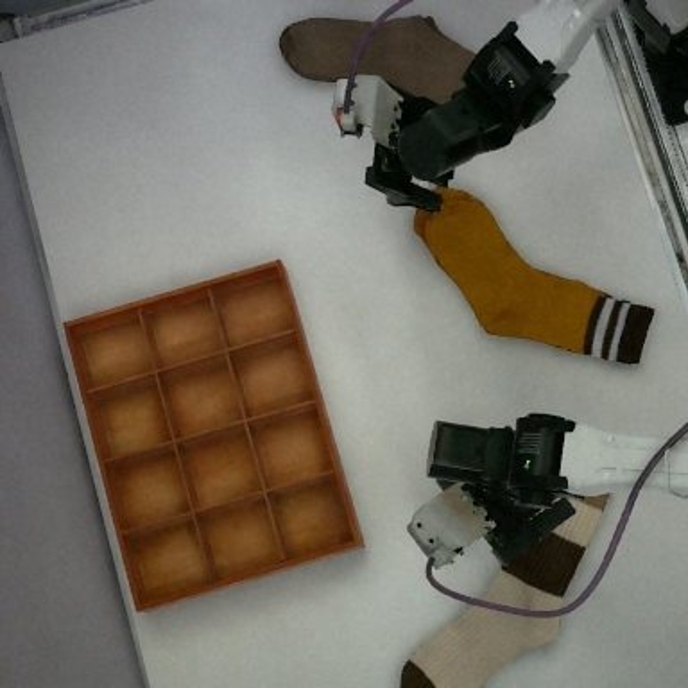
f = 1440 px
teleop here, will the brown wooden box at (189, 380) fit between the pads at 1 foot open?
Yes

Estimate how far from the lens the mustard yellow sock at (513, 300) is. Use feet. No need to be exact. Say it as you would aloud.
Six feet

